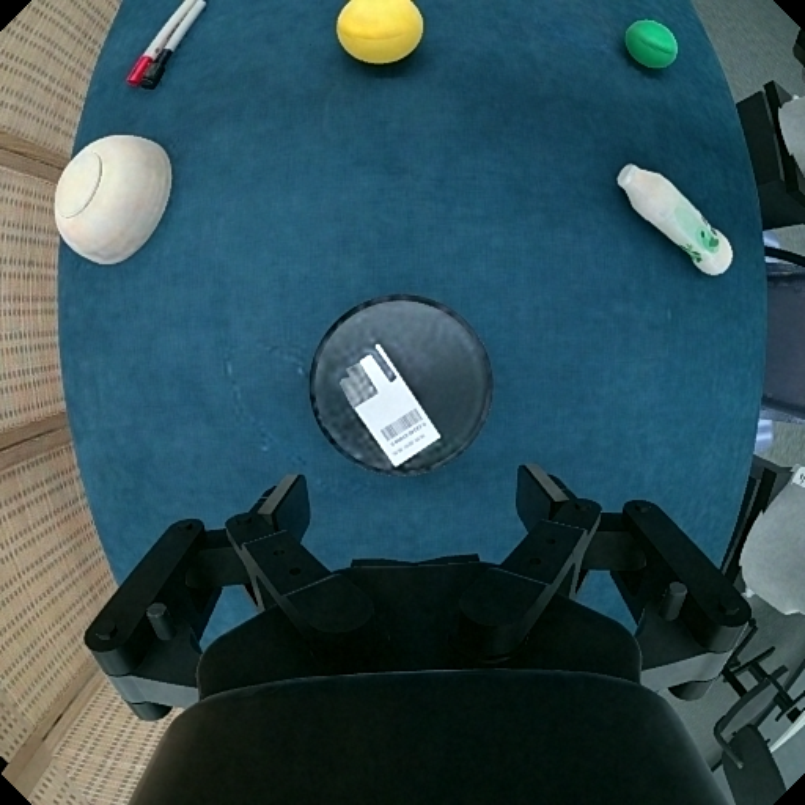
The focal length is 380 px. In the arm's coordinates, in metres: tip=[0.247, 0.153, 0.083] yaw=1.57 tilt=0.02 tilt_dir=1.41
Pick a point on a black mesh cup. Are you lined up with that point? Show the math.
Black mesh cup: pixel (384, 406)
Where the gripper would land: (410, 470)
Offset right in the picture: about -0.010 m
Offset up in the picture: about 0.030 m
Picture right, in the arm's axes = (cos(yaw), sin(yaw)) = (cos(1.57), sin(1.57)) = (0.001, 1.000)
Picture up, in the arm's axes = (-sin(yaw), cos(yaw)) = (-1.000, 0.001)
Move = offset right * picture right + offset up * picture up = -0.010 * (0.001, 1.000) + 0.030 * (-1.000, 0.001) = (-0.030, -0.010) m
Target = tip + move = (0.247, 0.153) + (-0.030, -0.010) = (0.217, 0.143) m
Distance to move = sqrt((-0.030)^2 + (-0.010)^2) = 0.032 m
Lined up (within 0.02 m)? 0.032 >= 0.02, so no
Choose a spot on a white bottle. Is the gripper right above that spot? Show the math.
White bottle: pixel (681, 228)
Where the gripper would land: (410, 470)
Offset right in the picture: about 0.217 m
Offset up in the picture: about 0.143 m
Picture right, in the arm's axes = (cos(yaw), sin(yaw)) = (cos(1.57), sin(1.57)) = (0.001, 1.000)
Picture up, in the arm's axes = (-sin(yaw), cos(yaw)) = (-1.000, 0.001)
Move = offset right * picture right + offset up * picture up = 0.217 * (0.001, 1.000) + 0.143 * (-1.000, 0.001) = (-0.143, 0.217) m
Target = tip + move = (0.247, 0.153) + (-0.143, 0.217) = (0.104, 0.370) m
Distance to move = sqrt((-0.143)^2 + 0.217^2) = 0.260 m
Lined up (within 0.02 m)? 0.260 >= 0.02, so no
